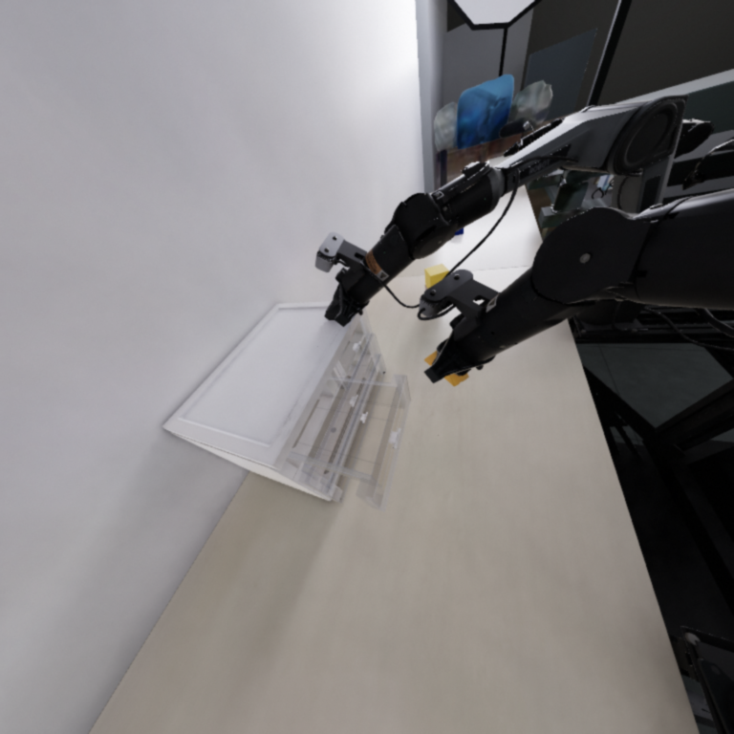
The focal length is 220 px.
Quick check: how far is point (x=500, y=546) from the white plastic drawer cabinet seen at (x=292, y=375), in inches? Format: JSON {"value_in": 17}
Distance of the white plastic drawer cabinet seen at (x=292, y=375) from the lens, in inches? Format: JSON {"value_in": 14}
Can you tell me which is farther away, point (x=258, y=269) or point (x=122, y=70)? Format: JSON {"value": "point (x=258, y=269)"}
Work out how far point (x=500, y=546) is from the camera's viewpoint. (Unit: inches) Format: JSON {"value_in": 13}
